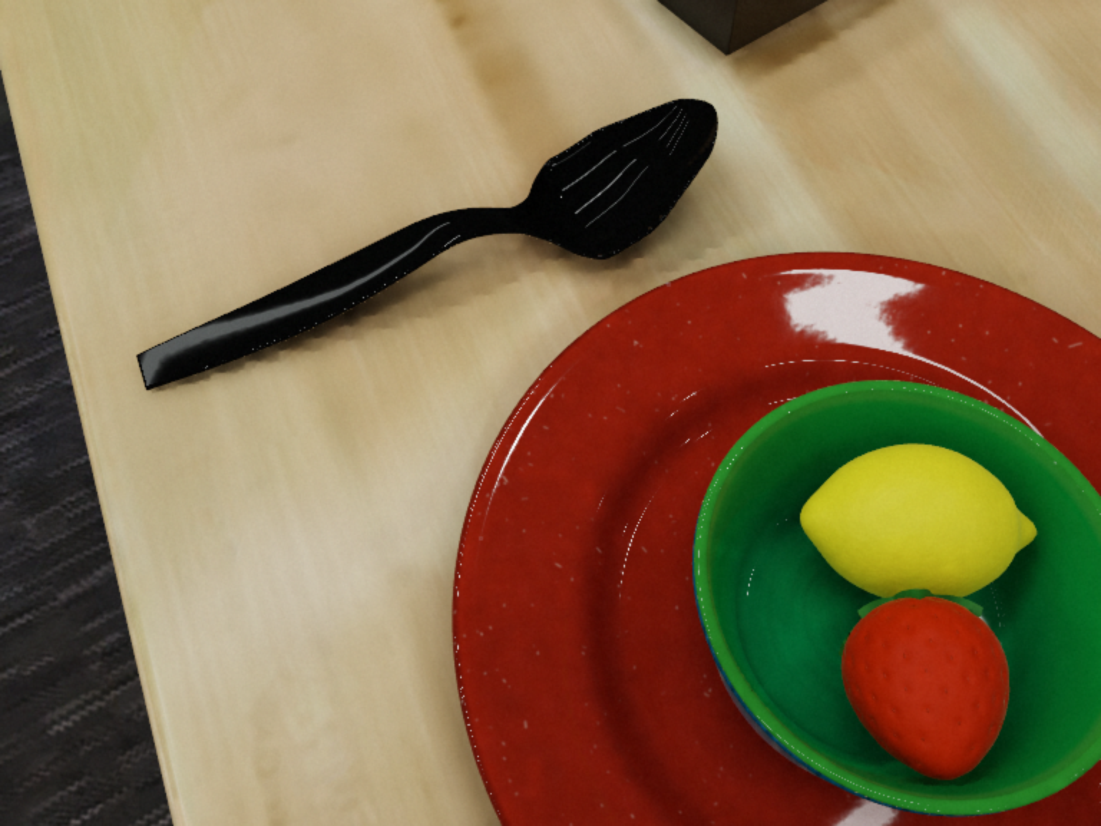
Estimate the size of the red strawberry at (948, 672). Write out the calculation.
Real size ≈ 4.1 cm
Edge pixels: (858, 717), (1002, 646)
Size in pixels = √((1002 − 858)² + (717 − 646)²) = 161 px
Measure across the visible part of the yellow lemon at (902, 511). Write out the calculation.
Real size ≈ 4.9 cm
Edge pixels: (851, 460), (980, 589)
Size in pixels = √((980 − 851)² + (589 − 460)²) = 182 px
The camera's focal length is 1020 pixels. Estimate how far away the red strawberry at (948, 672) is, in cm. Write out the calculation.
Distance = focal length × real size / size in pixels = 1020 × 4.1 / 161 = 26.0 cm
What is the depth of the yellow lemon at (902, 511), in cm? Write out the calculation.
Distance = focal length × real size / size in pixels = 1020 × 4.9 / 182 = 27.5 cm
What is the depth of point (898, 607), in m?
0.269
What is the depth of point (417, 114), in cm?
42.4
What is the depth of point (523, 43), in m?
0.444
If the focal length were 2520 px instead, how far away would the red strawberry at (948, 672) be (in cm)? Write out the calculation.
Distance = focal length × real size / size in pixels = 2520 × 4.1 / 161 = 64.2 cm
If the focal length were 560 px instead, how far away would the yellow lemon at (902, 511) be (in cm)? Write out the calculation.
Distance = focal length × real size / size in pixels = 560 × 4.9 / 182 = 15.1 cm
